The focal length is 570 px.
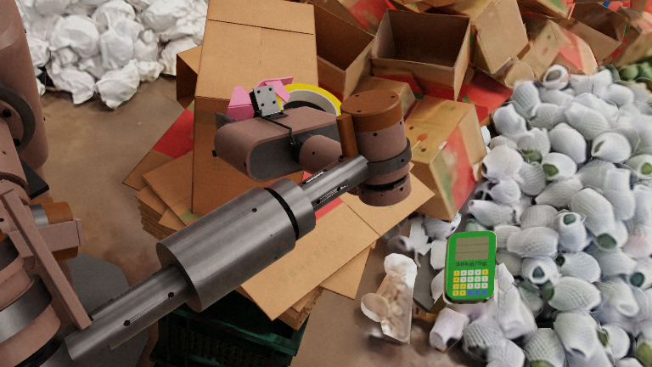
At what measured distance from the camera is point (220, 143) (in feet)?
2.111

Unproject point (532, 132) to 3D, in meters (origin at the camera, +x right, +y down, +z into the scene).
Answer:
(0.797, -0.198, 2.192)

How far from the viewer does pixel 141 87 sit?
7.531 feet

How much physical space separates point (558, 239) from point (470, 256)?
440 millimetres

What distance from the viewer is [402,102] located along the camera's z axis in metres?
1.991

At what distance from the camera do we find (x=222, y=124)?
0.734m

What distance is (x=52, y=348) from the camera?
1.164ft

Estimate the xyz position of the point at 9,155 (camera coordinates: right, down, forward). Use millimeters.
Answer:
(-401, -36, 721)

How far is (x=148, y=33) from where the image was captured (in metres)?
2.297

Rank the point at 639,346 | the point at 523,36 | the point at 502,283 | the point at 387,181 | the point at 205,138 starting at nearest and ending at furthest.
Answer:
the point at 387,181
the point at 205,138
the point at 502,283
the point at 639,346
the point at 523,36

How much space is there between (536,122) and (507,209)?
0.387 m

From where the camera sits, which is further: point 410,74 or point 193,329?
point 410,74

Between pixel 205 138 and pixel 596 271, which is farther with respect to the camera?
pixel 596 271

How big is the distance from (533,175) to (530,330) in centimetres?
57.0

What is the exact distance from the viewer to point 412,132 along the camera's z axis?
6.478 feet

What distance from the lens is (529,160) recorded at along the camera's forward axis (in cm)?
214.9

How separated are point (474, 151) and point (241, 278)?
5.691ft
